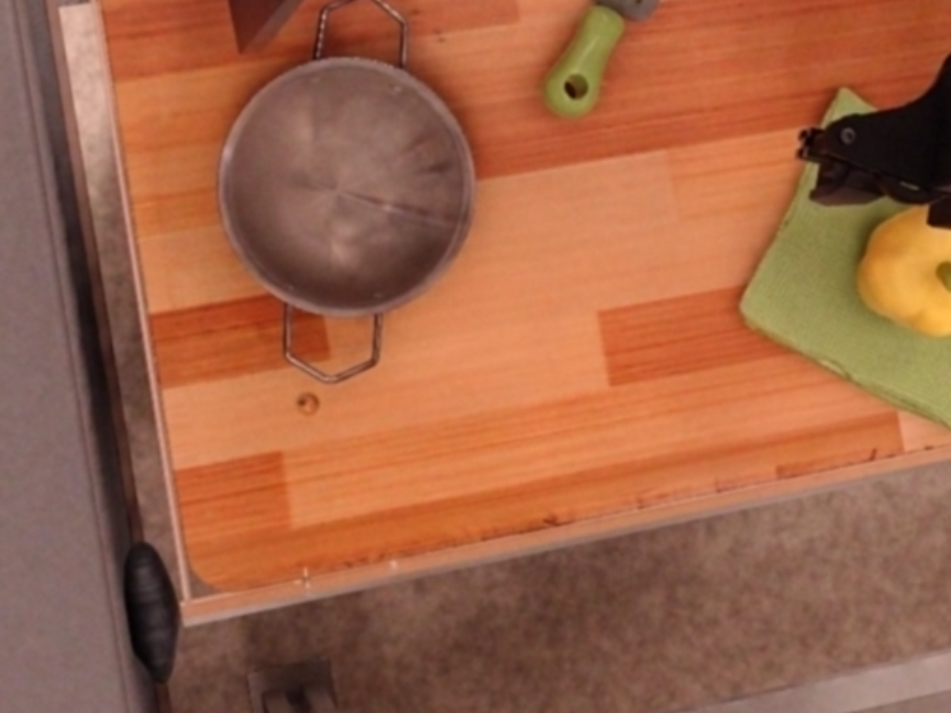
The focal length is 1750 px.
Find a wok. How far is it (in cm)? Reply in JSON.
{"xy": [360, 226], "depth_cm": 69.8}
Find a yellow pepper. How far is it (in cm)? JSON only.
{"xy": [948, 266], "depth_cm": 65.8}
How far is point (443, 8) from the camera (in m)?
0.710
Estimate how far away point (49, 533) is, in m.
0.464
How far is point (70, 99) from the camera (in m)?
1.174
